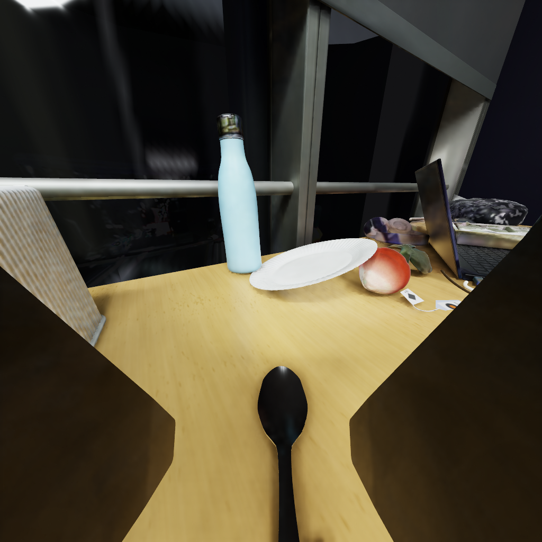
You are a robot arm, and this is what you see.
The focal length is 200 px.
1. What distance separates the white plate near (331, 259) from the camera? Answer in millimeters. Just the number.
366
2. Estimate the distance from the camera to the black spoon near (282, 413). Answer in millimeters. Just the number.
151
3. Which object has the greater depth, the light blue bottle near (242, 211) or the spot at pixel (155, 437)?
light blue bottle near (242, 211)
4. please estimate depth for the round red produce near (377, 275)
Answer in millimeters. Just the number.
292
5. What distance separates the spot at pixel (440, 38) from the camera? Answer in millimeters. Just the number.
618
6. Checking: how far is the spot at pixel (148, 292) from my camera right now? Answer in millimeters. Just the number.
326
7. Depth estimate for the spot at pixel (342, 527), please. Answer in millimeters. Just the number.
102
